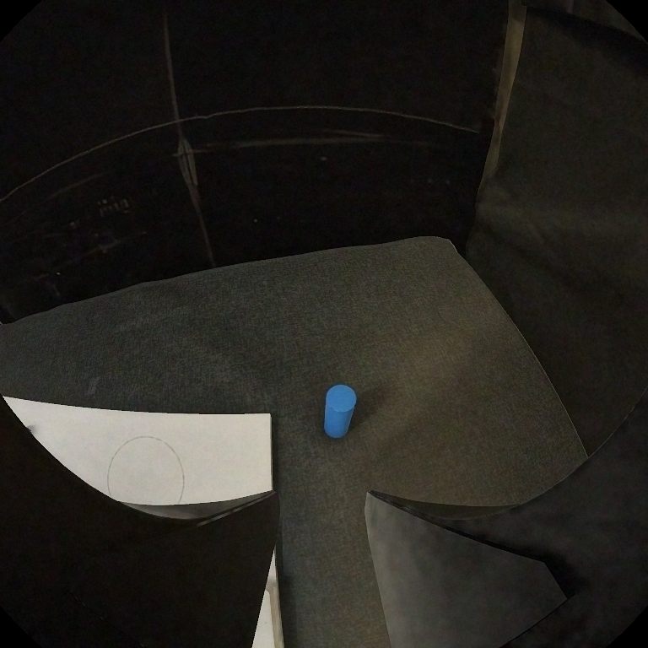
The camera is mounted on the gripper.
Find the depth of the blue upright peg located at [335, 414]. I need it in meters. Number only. 0.15
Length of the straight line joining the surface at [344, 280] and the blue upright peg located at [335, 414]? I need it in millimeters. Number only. 153
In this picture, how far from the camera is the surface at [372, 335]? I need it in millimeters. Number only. 238
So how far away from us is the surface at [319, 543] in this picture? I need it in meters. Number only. 0.14
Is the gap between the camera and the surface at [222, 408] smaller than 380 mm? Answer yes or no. yes
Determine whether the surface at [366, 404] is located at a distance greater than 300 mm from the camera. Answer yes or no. no
